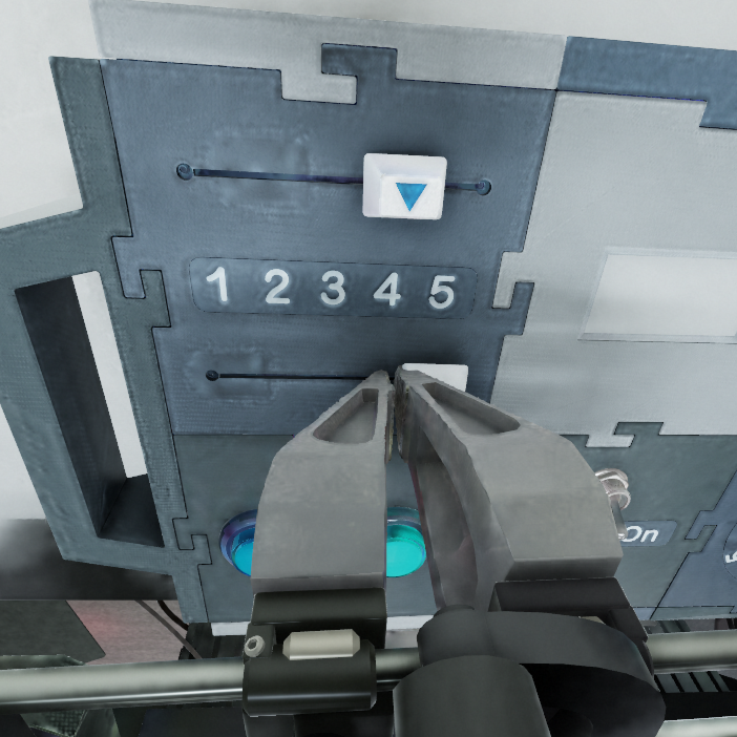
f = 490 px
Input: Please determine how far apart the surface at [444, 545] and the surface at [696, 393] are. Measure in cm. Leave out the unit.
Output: 10.6
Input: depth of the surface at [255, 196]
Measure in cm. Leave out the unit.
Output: 12.0
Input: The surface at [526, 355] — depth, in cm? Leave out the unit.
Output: 14.7
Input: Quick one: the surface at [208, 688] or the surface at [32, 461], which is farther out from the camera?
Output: surface at [32, 461]
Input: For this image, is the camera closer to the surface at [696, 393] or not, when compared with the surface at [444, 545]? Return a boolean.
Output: False
